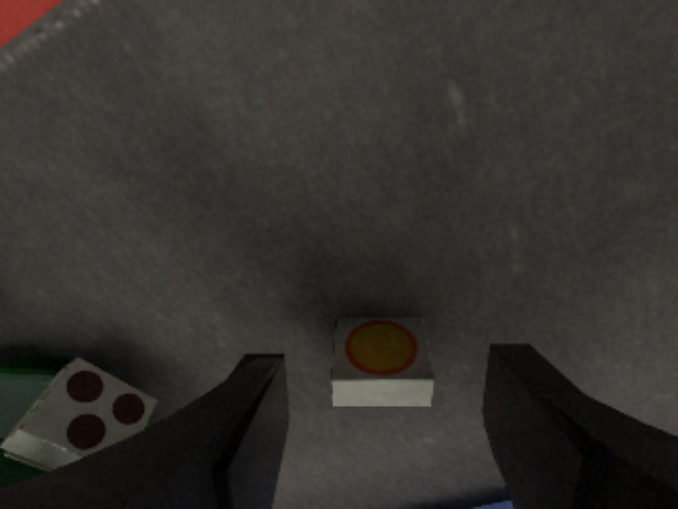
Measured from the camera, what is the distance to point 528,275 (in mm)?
118

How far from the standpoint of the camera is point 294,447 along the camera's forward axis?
18.2 cm

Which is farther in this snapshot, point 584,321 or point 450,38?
point 584,321

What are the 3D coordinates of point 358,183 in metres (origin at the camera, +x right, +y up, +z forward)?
(0.006, 0.019, 0.105)

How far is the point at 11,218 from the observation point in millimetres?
118

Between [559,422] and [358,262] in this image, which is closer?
[559,422]

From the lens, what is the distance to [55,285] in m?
0.132

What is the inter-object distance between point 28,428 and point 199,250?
6.5 centimetres

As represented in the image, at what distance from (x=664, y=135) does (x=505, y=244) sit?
1.80 inches

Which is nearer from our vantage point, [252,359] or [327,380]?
[252,359]

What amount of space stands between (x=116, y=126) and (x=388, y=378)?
0.096m

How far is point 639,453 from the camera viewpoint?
1.92 inches

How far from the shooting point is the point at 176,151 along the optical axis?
0.338 ft

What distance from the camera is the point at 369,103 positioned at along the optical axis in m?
0.093

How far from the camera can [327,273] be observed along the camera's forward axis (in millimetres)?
122

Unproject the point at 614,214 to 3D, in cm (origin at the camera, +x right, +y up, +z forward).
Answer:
(7.8, 1.1, 10.5)

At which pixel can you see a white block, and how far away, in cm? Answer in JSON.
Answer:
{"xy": [377, 367], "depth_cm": 11.4}

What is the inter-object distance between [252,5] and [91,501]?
88 millimetres
